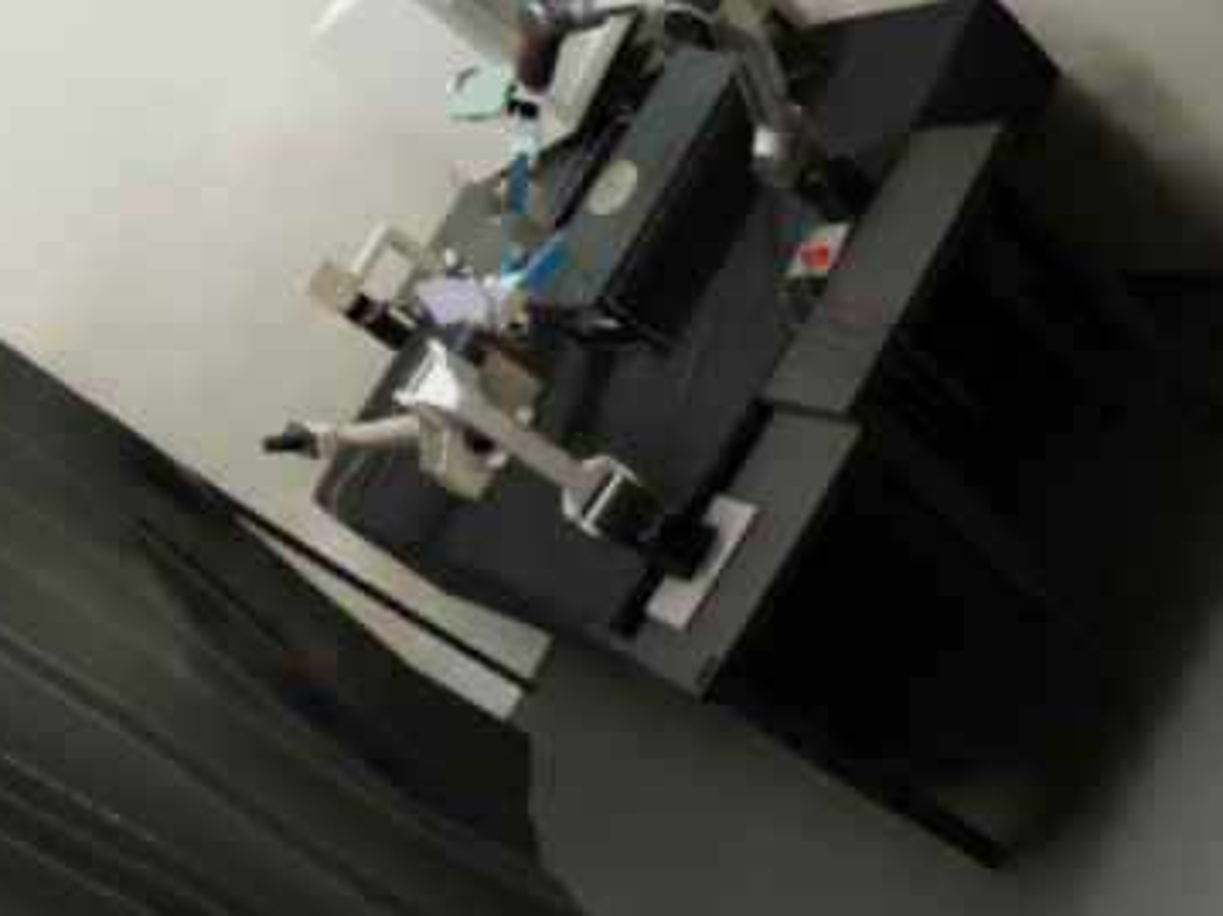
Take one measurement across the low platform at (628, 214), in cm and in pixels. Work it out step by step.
Actual size ≈ 51.6 cm
Edge pixels: (591, 350), (669, 65)
Apparent size = √((669 - 591)² + (350 - 65)²) = 295 px
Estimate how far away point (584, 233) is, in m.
2.063
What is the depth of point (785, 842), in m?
2.081
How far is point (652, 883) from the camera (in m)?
2.277
